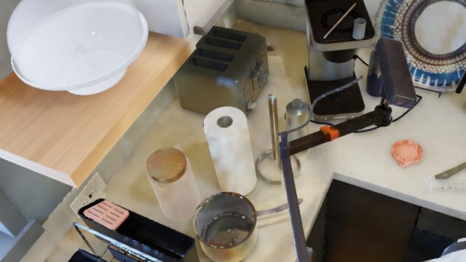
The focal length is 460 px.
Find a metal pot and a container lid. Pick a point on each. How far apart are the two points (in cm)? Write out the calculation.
Metal pot: at (237, 238), depth ~ 127.4 cm
Container lid: at (161, 169), depth ~ 121.7 cm
Offset in the image plane ~ 28.5 cm
Depth offset = 127.4 - 121.7 = 5.7 cm
Straight-line distance = sqrt(offset in the image plane**2 + depth offset**2) = sqrt(28.5**2 + 5.7**2) = 29.1 cm
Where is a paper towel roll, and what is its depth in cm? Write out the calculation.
Position in the image: (228, 126)
Edge pixels: (211, 156), (251, 146)
Size in the image = sqrt((251 - 211)**2 + (156 - 146)**2) = 41 px
Physical size ~ 11.2 cm
Distance = focal length * physical size / size in the image = 460 * 11.2 / 41 = 125.7 cm
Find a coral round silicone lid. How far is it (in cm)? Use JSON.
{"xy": [401, 148], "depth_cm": 141.9}
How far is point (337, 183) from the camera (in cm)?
146.9
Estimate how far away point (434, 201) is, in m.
1.286
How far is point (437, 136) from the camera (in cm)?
143.8
